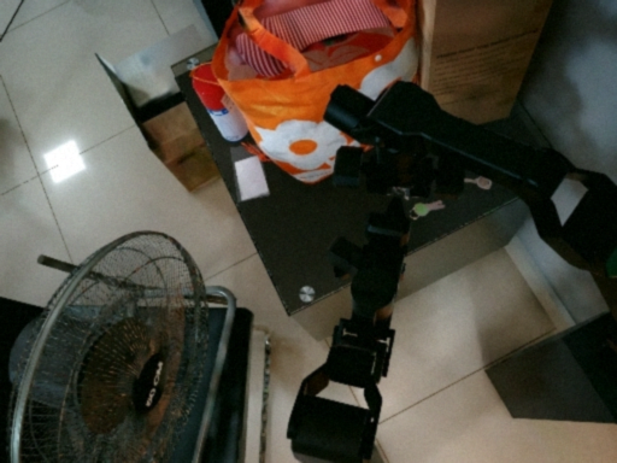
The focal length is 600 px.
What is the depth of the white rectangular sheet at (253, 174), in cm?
126.5
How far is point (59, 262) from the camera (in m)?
1.195
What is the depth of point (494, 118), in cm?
119.2
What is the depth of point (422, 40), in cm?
97.0
